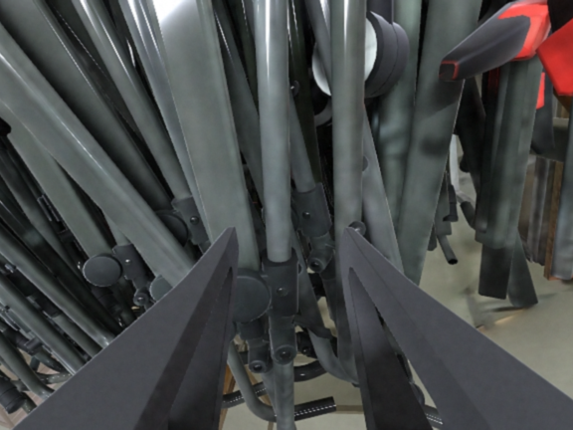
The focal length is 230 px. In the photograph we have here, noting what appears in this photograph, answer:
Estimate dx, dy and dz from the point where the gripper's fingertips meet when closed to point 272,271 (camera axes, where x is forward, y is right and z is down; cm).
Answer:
(5.9, -1.1, 2.8)

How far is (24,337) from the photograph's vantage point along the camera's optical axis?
0.45 metres

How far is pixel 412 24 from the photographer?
179 millimetres

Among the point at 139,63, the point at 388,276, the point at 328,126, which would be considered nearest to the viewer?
the point at 388,276

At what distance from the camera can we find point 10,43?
0.12 meters

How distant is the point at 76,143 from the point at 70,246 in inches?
13.73

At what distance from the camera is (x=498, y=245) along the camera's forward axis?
0.887 ft

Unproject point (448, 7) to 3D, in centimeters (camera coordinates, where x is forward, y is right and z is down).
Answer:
(14.5, 9.8, -12.7)

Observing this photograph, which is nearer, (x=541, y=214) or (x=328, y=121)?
(x=328, y=121)

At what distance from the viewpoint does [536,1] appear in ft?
0.46

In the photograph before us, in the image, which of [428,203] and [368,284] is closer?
[368,284]

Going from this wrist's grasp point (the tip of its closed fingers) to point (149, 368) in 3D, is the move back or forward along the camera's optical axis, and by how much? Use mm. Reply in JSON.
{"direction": "back", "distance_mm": 58}

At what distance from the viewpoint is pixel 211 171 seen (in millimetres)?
128

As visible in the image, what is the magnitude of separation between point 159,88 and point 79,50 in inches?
3.52

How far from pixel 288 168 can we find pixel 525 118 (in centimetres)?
23.3

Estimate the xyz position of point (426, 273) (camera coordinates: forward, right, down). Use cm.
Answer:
(130.9, 76.6, 31.9)

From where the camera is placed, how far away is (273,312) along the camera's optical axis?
16.6 centimetres

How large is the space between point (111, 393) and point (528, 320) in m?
2.02

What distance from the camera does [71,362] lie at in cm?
33.1

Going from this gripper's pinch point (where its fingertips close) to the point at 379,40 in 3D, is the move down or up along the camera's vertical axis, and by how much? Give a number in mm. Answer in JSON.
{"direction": "up", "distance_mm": 114}

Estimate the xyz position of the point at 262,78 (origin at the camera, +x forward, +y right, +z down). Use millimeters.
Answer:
(120, -13, -72)

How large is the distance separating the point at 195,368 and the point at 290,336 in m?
0.12

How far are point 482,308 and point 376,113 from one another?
1672 millimetres

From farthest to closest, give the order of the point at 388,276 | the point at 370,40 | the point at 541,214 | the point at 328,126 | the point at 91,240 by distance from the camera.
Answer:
the point at 541,214, the point at 328,126, the point at 91,240, the point at 370,40, the point at 388,276

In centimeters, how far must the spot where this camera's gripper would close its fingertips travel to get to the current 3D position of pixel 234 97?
10.3

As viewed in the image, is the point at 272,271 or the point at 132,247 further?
the point at 132,247

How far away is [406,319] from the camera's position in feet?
0.17
